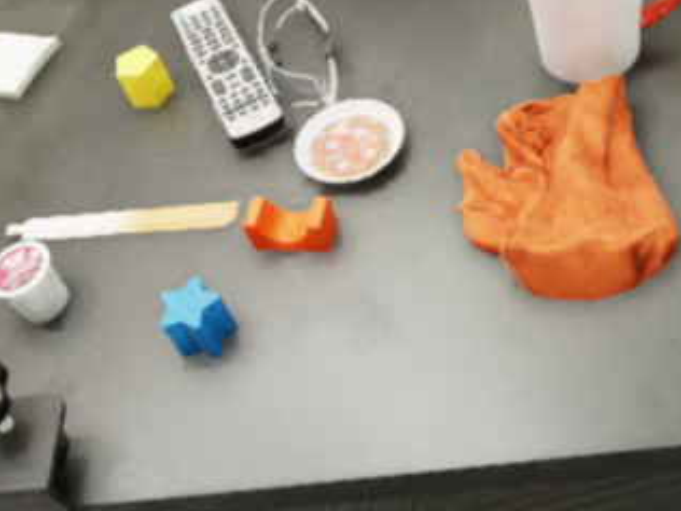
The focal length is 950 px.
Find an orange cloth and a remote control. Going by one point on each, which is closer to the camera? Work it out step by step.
Orange cloth: at (619, 233), depth ≈ 59.6 cm
Remote control: at (203, 39), depth ≈ 86.0 cm
Depths: 59.6 < 86.0
Closer to the camera: orange cloth
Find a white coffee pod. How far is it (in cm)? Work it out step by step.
Location: (42, 296)
Edges: (0, 252), (60, 312)
Apparent size = √((60 - 0)² + (312 - 252)²) = 85 px
Real size ≈ 6.3 cm
Depth = focal length × real size / apparent size = 950 × 6.3 / 85 = 70.4 cm
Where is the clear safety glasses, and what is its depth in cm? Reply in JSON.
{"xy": [296, 83], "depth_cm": 77.8}
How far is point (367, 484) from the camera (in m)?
0.575
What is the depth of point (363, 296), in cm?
65.6
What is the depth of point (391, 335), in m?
0.630
